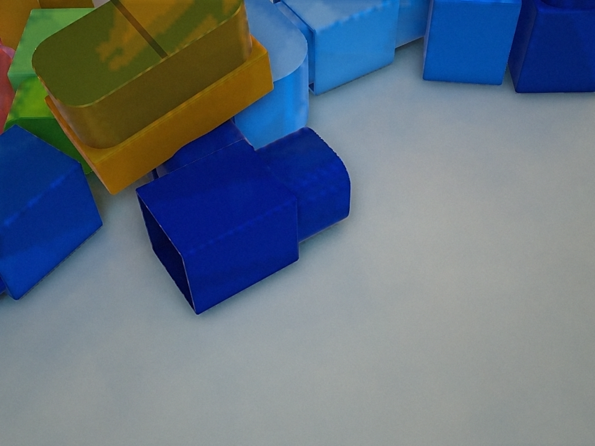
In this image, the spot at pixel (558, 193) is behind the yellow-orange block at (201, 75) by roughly 4 centimetres.
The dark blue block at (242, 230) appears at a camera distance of 21 centimetres.
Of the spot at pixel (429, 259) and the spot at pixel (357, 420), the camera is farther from the spot at pixel (429, 259).
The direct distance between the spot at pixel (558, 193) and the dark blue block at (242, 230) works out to 11 centimetres.
